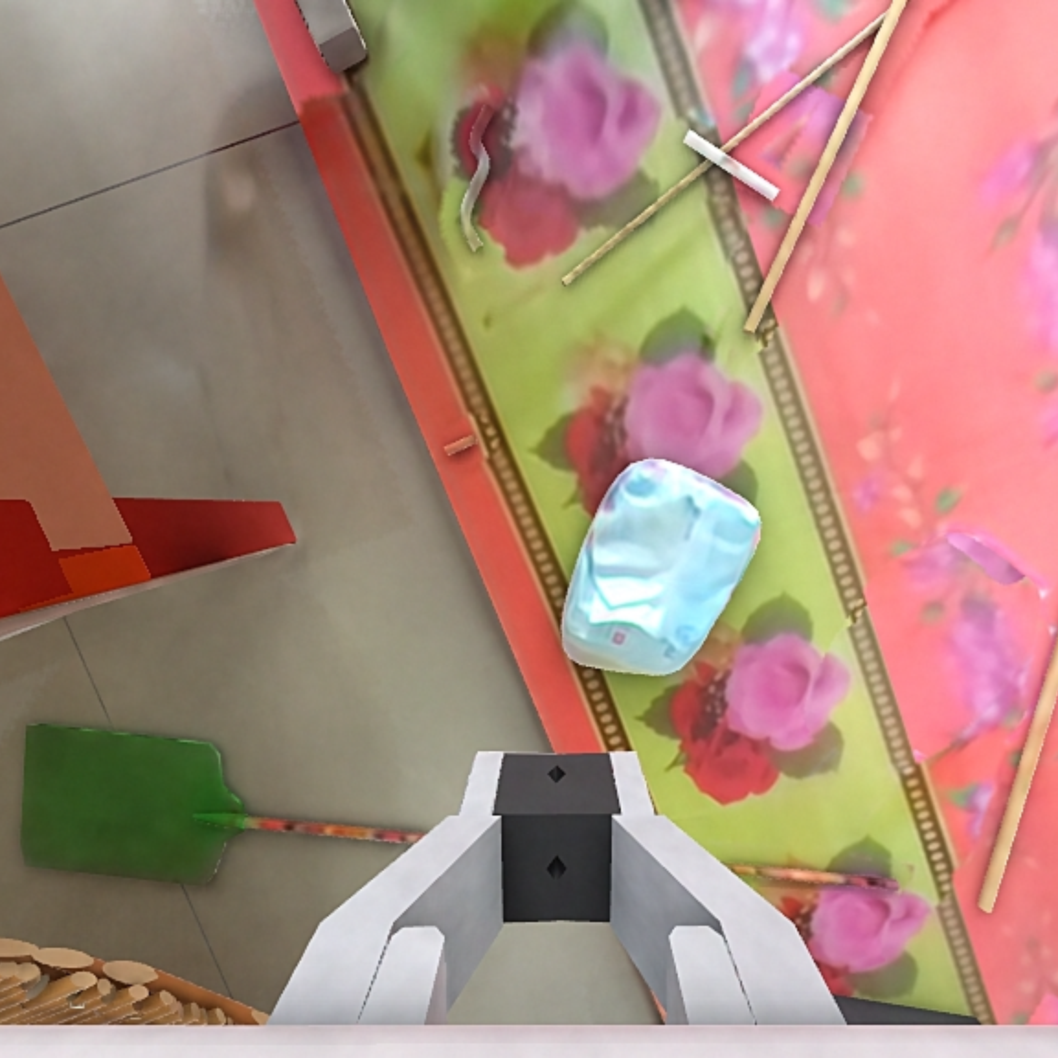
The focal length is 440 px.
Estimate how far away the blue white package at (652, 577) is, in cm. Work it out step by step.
Actual size ≈ 15.7 cm
Opposite edges: (606, 670), (703, 476)
Apparent size = √((703 - 606)² + (670 - 476)²) = 217 px
Distance from the camera = focal length × actual size / apparent size = 440 × 15.7 / 217 = 31.8 cm
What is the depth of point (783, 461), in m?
0.340
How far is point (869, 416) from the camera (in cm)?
33.6
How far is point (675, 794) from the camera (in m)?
0.371
